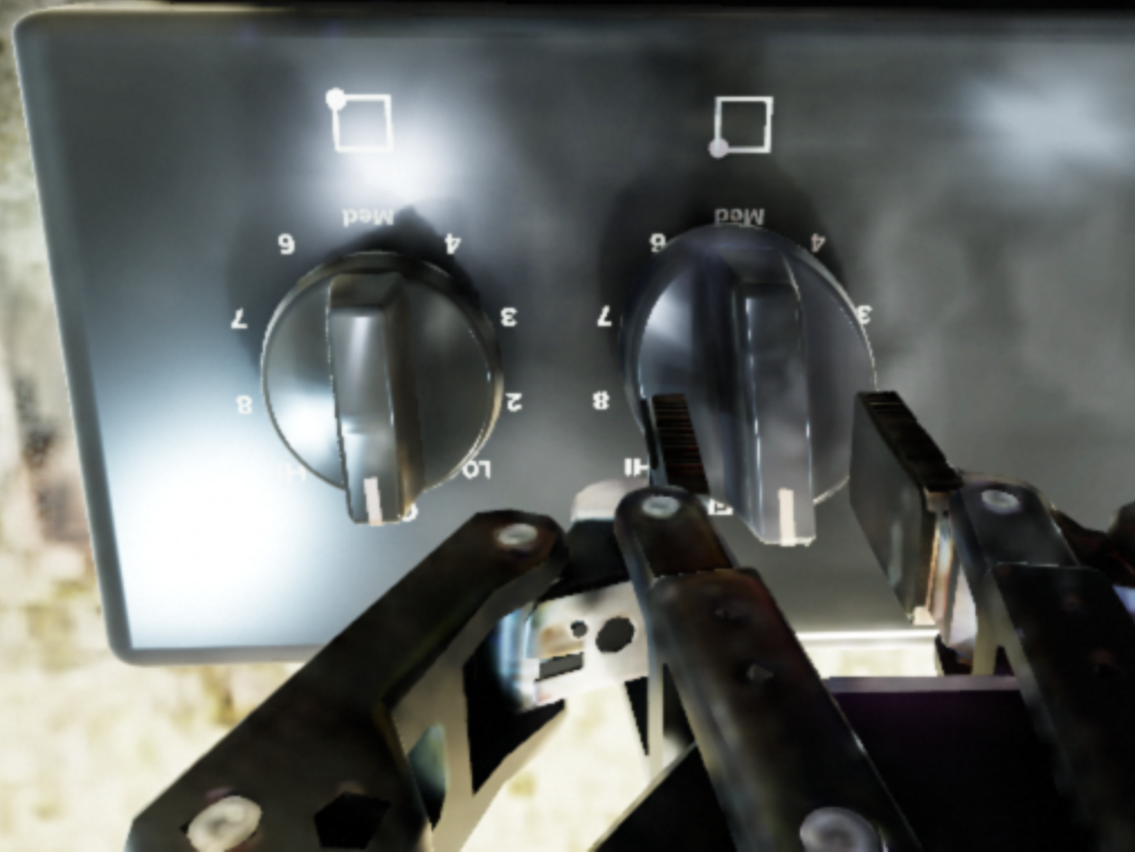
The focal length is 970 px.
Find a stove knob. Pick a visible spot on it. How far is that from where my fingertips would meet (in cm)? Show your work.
Where the fingertips would meet: at (766, 445), depth: about 17.1 cm
Stove knob: at (412, 376), depth: about 18.4 cm
Ahead = object depth - fingertip depth = 18.4 - 17.1 = 1.3 cm
Right of the fingertips: about -6.5 cm
Down from the fingertips: about -1.1 cm
Total distance = sqrt(ahead^2 + right^2 + down^2) = sqrt(1.3^2 + (-6.5)^2 + (-1.1)^2) = 6.7 cm
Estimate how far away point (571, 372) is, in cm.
20.0
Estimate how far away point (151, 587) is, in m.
0.21
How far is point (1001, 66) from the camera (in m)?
0.19
